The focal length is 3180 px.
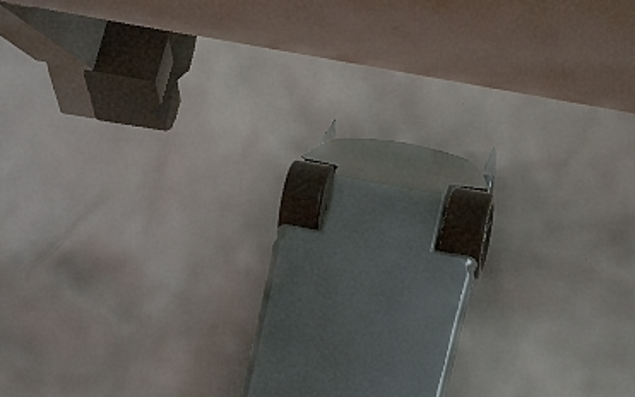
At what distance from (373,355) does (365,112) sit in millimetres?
52

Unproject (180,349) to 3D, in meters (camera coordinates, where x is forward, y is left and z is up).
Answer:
(0.449, 0.019, -0.021)

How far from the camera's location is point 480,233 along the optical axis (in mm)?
437

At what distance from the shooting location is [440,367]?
43.0cm

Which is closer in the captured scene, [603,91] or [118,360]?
[603,91]

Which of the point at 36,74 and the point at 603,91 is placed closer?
the point at 603,91

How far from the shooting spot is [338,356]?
431 mm

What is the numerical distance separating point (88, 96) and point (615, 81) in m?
0.09

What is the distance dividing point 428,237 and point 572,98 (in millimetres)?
83

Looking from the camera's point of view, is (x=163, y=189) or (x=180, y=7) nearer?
(x=180, y=7)

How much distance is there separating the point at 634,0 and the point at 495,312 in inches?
4.90

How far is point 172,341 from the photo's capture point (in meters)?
0.45

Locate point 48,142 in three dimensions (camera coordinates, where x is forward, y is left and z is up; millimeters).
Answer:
(469, 40, 8)

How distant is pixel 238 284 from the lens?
17.96 inches

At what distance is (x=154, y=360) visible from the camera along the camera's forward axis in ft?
1.48

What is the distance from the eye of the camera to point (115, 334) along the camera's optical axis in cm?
45.1

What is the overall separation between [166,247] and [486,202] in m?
0.05

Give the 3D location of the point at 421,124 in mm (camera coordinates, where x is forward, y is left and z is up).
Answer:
(468, -15, 11)

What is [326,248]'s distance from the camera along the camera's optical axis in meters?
0.44

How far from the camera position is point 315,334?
0.43 m

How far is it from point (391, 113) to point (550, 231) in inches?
1.24
